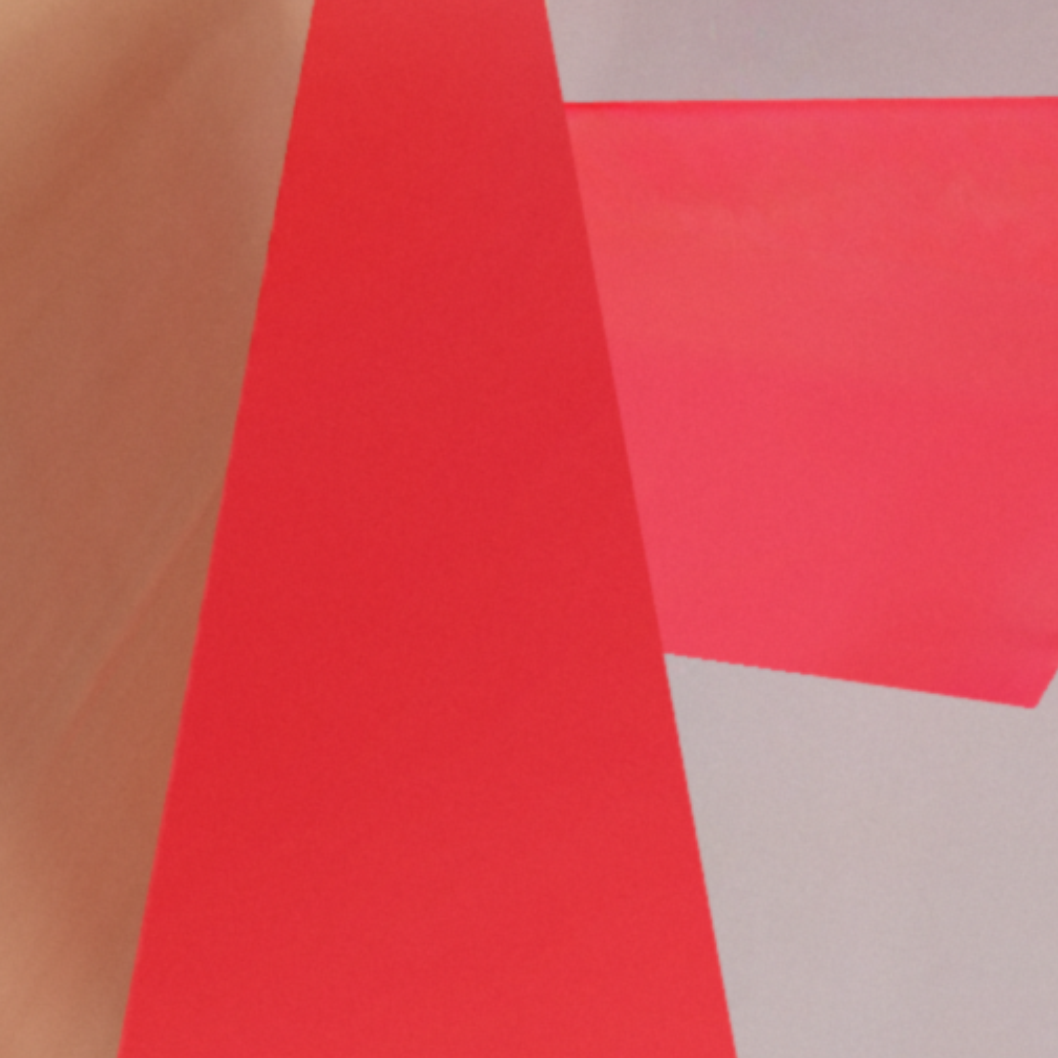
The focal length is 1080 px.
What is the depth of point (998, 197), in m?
0.455
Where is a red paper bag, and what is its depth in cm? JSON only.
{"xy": [805, 288], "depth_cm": 46.8}
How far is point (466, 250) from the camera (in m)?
0.139
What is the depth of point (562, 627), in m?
0.097
